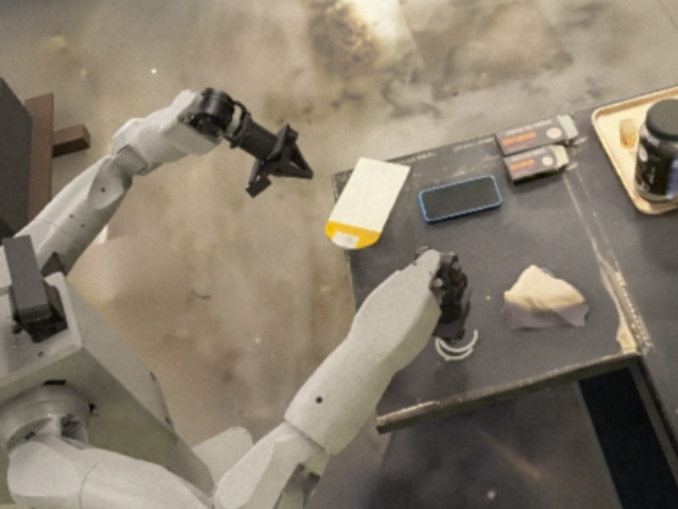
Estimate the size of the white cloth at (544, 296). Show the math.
True span ≈ 14.0 cm
Edge pixels: (504, 299), (582, 294)
Span in pixels = √((582 − 504)² + (299 − 294)²) = 78 px
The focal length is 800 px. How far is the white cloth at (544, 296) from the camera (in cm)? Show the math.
Distance from the camera = focal length × true span / span in pixels = 800 × 14.0 / 78 = 143.6 cm
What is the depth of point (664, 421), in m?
1.33
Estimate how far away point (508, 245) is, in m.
1.55
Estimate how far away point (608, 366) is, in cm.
139.2
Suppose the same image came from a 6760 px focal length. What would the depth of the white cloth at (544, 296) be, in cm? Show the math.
Distance from the camera = focal length × true span / span in pixels = 6760 × 14.0 / 78 = 1213.3 cm
